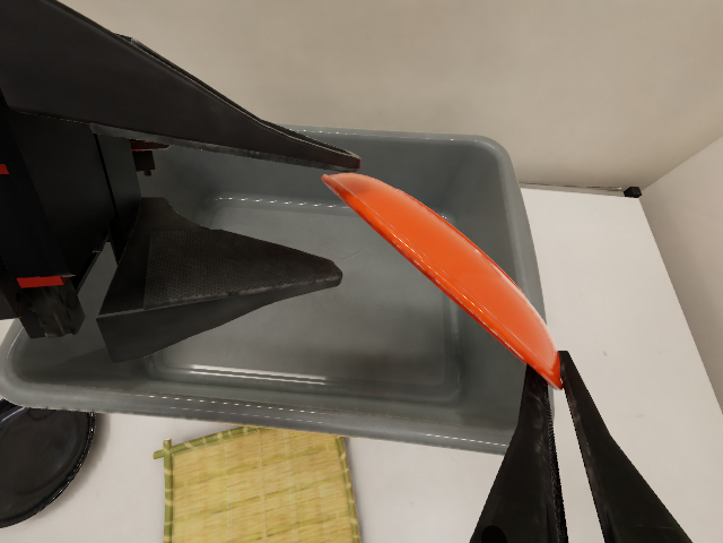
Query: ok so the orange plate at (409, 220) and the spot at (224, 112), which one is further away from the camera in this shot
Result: The orange plate at (409, 220).
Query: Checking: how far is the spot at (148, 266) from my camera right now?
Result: Looks like 4 inches.
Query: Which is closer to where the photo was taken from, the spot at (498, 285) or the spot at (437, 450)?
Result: Going with the spot at (498, 285).
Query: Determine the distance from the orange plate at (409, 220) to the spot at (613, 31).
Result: About 18 inches.
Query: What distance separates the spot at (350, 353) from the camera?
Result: Roughly 16 inches from the viewpoint.
